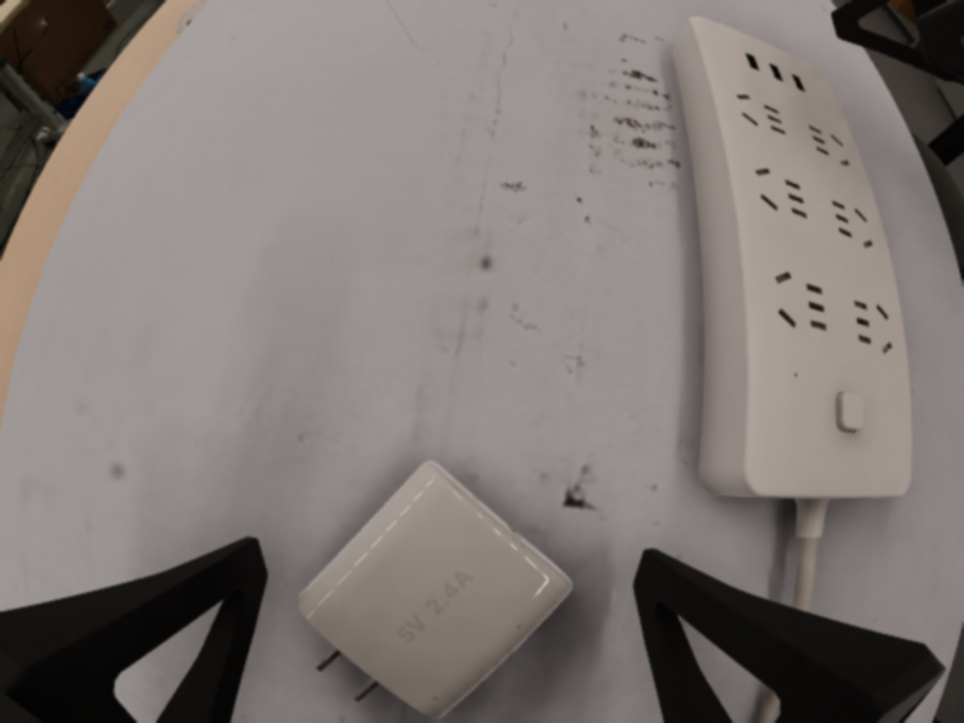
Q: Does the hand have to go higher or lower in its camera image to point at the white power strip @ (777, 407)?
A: up
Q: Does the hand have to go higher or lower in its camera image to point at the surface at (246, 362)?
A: up
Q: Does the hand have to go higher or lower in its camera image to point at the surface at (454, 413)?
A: up
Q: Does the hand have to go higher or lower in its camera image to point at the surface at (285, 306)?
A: up
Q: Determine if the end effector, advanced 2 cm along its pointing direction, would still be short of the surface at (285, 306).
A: yes
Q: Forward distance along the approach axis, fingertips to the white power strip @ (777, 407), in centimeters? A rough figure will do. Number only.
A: 1
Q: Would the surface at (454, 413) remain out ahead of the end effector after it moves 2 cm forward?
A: yes
